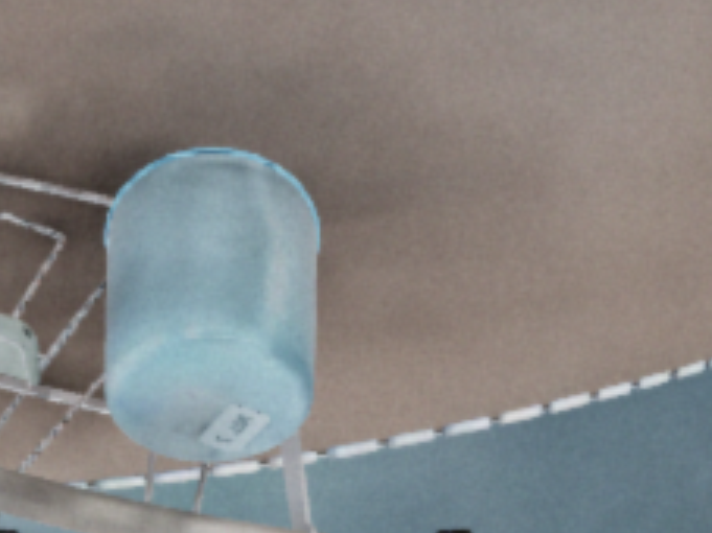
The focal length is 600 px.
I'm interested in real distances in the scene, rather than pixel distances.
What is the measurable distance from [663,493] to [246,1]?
1.76 m

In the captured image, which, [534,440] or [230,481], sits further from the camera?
[534,440]

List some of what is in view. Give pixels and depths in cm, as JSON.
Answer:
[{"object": "white cup rack", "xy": [64, 506], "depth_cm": 16.0}, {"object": "light blue cup", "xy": [252, 340], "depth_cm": 16.8}]

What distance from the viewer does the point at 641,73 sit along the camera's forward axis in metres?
0.34

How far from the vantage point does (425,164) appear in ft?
1.09

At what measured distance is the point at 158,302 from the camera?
0.17 metres

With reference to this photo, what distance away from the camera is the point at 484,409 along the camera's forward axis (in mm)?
392

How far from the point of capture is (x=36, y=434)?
0.33 meters

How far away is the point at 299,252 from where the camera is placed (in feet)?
0.70

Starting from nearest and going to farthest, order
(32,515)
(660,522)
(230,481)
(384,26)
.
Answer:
1. (32,515)
2. (384,26)
3. (230,481)
4. (660,522)

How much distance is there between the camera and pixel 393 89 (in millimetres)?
315

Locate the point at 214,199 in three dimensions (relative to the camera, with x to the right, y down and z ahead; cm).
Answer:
(-4.9, -2.4, 20.3)

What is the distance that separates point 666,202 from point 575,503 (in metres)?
1.32

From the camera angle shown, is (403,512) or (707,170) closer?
(707,170)

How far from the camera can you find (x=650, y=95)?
1.140ft

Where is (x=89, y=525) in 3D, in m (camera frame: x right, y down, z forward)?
(-0.081, 0.082, 0.161)

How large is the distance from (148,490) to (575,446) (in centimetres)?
135.3

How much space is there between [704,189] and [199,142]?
33.8 centimetres
